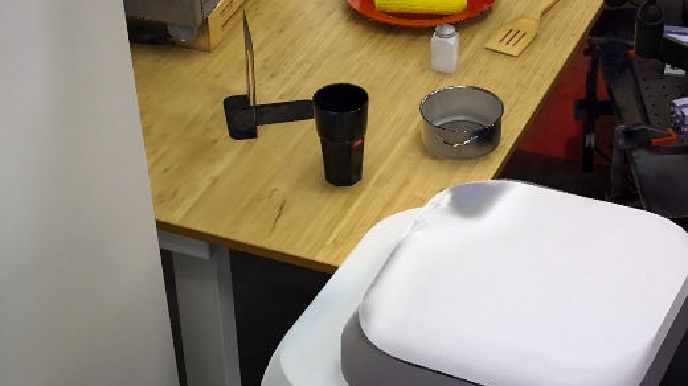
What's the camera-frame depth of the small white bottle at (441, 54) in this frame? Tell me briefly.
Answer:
About 8.7 feet.
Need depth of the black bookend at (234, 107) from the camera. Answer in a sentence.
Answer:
I'd estimate 8.5 feet.
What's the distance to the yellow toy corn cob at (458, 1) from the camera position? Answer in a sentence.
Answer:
It's 9.1 feet away.
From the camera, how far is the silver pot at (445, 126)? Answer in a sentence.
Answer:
Its depth is about 8.3 feet.
